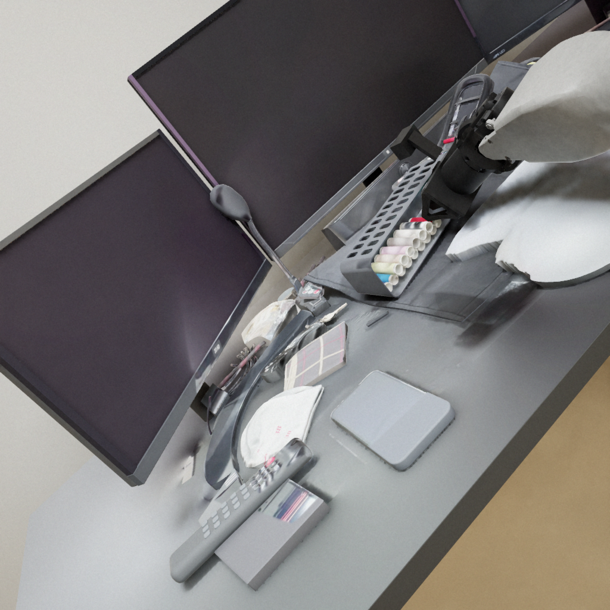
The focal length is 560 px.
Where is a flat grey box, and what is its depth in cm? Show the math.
Position in the image: (286, 531)
Endpoints: (234, 571), (309, 491)
Span in pixels = √((309 - 234)² + (571 - 491)²) = 110 px
Actual span ≈ 10.7 cm
Distance from the camera = focal length × actual span / span in pixels = 560 × 10.7 / 110 = 54.5 cm
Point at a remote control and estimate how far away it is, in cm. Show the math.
Position in the image: (247, 504)
Endpoints: (170, 574), (304, 444)
Span in pixels = √((304 - 170)² + (574 - 444)²) = 187 px
Actual span ≈ 19.7 cm
Distance from the camera = focal length × actual span / span in pixels = 560 × 19.7 / 187 = 59.0 cm
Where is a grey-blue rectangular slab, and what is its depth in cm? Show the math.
Position in the image: (419, 414)
Endpoints: (367, 448), (415, 386)
Span in pixels = √((415 - 367)² + (448 - 386)²) = 78 px
Actual span ≈ 8.6 cm
Distance from the camera = focal length × actual span / span in pixels = 560 × 8.6 / 78 = 61.7 cm
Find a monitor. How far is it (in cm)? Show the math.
Position in the image: (82, 314)
Endpoints: (45, 208), (238, 442)
Span in pixels = √((238 - 45)² + (442 - 208)²) = 303 px
Actual span ≈ 40.5 cm
Distance from the camera = focal length × actual span / span in pixels = 560 × 40.5 / 303 = 74.9 cm
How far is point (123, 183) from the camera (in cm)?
82.1
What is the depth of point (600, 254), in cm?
58.0
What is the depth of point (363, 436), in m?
0.595
